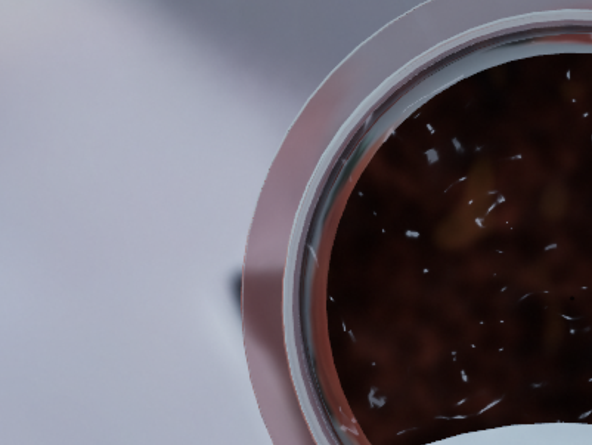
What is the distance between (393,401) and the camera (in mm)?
149

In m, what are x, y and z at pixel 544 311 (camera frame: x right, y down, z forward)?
(0.024, 0.009, 0.148)

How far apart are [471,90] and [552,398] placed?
0.031 m

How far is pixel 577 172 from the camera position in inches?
5.78

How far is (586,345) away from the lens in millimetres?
146

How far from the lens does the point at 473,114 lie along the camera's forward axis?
147 mm

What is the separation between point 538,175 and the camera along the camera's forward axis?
146 millimetres

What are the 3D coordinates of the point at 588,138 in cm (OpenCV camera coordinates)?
(2.9, -0.8, 14.7)

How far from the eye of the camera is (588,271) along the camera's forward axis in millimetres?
147

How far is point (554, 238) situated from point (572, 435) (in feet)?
0.202

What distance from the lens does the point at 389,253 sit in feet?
0.497

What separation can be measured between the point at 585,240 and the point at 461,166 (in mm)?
14

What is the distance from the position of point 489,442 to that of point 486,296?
0.203ft

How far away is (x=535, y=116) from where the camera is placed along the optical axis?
148 millimetres

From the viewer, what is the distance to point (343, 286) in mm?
149

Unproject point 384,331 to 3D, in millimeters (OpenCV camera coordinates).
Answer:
(9, 11, 148)
